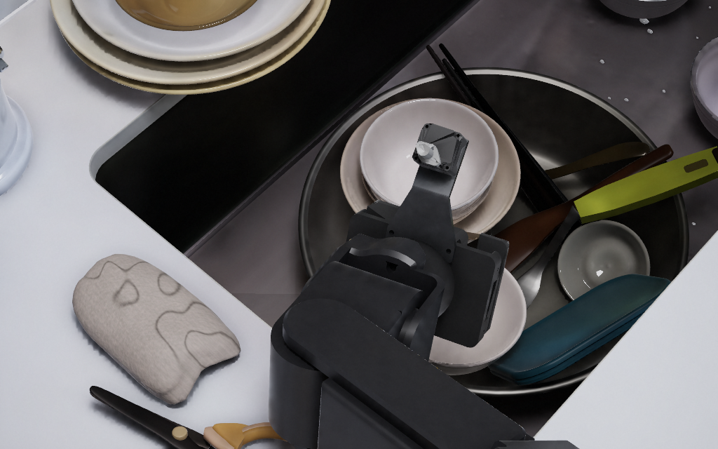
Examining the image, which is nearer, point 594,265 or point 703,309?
point 703,309

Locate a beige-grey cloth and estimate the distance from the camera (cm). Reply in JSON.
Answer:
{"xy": [168, 364], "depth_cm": 77.8}

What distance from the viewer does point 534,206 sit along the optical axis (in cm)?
107.0

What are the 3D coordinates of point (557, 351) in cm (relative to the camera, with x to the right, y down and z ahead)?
(14.6, 9.3, 92.4)

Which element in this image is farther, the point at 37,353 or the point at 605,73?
the point at 605,73

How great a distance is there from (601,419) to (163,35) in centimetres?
41.5

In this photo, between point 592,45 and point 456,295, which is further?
point 592,45

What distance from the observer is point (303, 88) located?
1073 millimetres

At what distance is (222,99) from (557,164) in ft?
1.01

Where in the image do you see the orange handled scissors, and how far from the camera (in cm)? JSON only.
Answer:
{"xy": [228, 436], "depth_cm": 76.5}

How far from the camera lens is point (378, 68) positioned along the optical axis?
115.6cm

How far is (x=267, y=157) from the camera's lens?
1.09 m

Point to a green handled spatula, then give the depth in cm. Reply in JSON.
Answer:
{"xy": [663, 175], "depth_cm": 100.7}

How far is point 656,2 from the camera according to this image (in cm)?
114.1

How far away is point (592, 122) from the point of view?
3.514 feet

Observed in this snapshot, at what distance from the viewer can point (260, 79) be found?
1.01 m

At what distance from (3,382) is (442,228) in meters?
0.30

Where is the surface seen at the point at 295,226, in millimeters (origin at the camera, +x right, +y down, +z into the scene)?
(-55, 2, 1082)

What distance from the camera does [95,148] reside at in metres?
0.90

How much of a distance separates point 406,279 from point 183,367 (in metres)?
0.15
